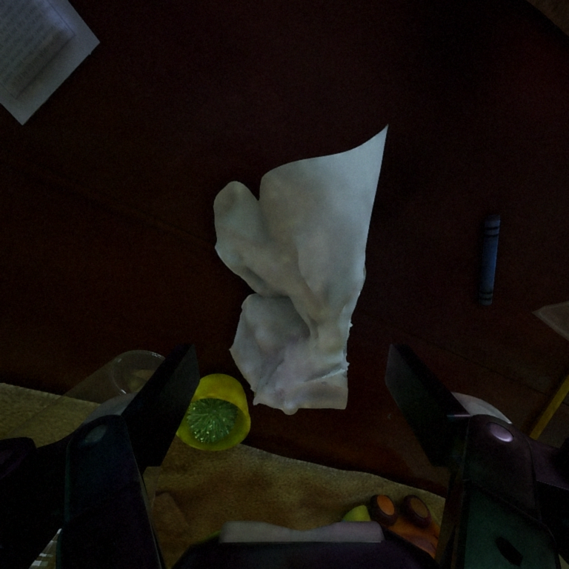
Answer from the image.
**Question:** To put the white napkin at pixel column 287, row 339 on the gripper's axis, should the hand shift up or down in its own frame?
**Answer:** Down.

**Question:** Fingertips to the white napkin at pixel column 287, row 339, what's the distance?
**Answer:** 4.4 cm.

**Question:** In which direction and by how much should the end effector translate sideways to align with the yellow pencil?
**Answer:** Right: 27.8 cm.

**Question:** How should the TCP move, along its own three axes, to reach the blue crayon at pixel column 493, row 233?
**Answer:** Right: 14.8 cm, then up: 4.8 cm, then forward: 6.9 cm.

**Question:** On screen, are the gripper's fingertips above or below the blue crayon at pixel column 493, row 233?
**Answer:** Below.

